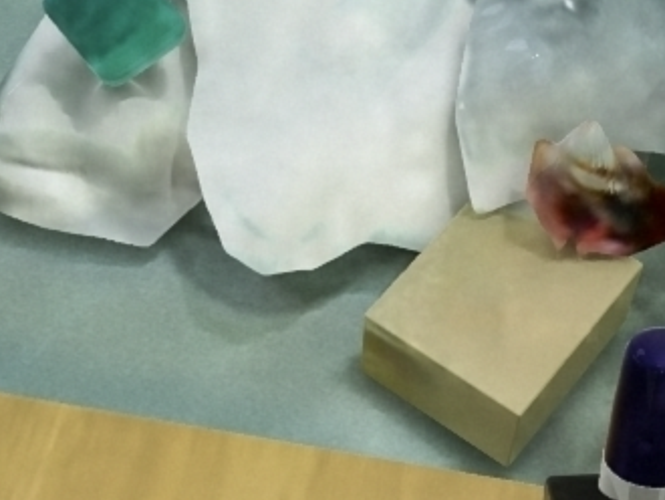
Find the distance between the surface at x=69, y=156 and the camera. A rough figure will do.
Around 0.86 m.
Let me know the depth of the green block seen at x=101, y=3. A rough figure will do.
Around 0.81 m.
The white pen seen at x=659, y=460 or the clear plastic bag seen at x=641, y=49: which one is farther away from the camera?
The clear plastic bag.
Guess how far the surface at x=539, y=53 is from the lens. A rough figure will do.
Around 0.78 m.
